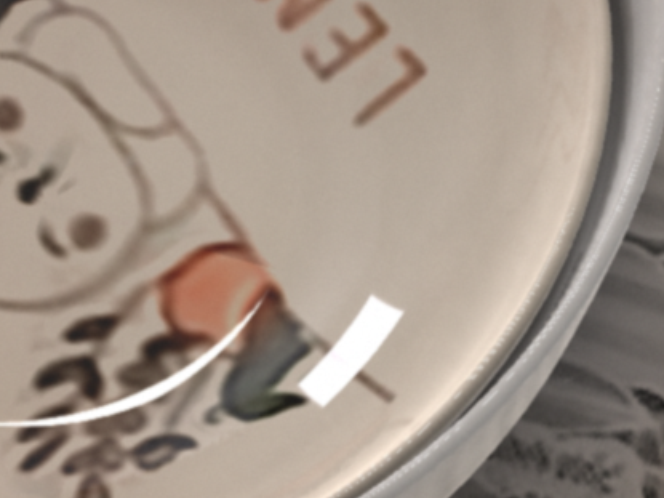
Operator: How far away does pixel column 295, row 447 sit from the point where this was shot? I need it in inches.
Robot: 18.3 in.
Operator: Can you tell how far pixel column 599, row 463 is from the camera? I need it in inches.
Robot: Roughly 19.2 in from the viewpoint.
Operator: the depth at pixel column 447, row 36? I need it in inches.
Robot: Depth: 19.4 in.
